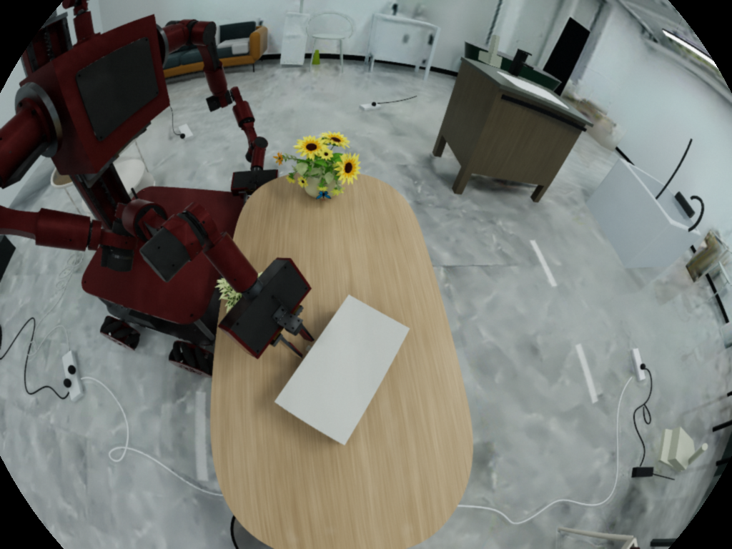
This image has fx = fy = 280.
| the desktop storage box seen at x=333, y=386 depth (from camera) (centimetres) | 44 |
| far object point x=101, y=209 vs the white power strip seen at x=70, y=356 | white power strip seen at x=70, y=356 |
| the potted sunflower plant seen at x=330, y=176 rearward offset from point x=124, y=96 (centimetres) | 35 |
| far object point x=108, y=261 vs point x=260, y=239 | point x=260, y=239 |
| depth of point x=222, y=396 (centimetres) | 47 |
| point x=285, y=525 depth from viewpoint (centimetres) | 35 |
